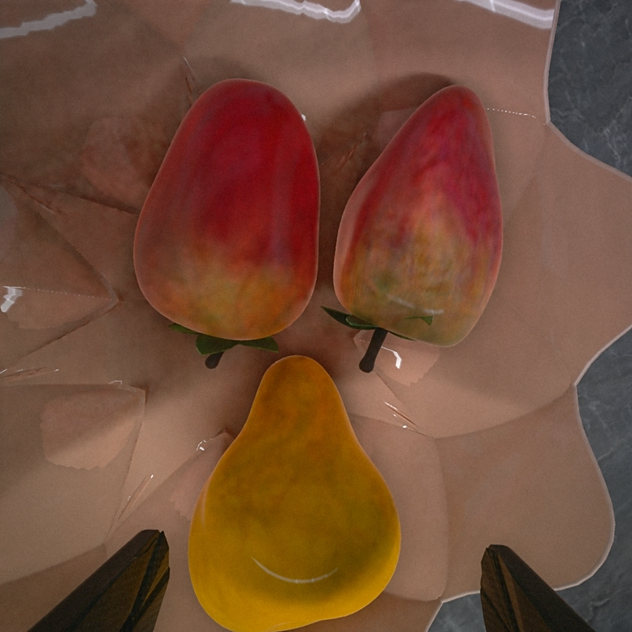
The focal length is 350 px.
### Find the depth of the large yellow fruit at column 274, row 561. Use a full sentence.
As far as I can tell, the large yellow fruit at column 274, row 561 is 3.3 inches from the camera.

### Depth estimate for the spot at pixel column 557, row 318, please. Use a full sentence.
Along the camera's viewing axis, the spot at pixel column 557, row 318 is 4.8 inches out.

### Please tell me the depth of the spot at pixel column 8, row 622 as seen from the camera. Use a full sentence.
From the viewpoint of this photo, the spot at pixel column 8, row 622 is 3.8 inches away.

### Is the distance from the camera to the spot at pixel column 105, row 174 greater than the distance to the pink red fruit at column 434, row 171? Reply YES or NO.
YES.

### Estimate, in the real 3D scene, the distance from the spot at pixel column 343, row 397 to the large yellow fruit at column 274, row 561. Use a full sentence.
The spot at pixel column 343, row 397 and the large yellow fruit at column 274, row 561 sit about 2.7 inches from each other.

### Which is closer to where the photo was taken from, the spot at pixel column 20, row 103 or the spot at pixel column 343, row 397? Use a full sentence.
Of the spot at pixel column 343, row 397 and the spot at pixel column 20, row 103, the one nearer the lens is the spot at pixel column 20, row 103.

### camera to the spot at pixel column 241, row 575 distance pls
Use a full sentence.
Looking through the camera, the spot at pixel column 241, row 575 is about 3.4 inches away.

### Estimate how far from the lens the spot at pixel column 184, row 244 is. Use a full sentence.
From the lens, the spot at pixel column 184, row 244 is about 3.3 inches away.

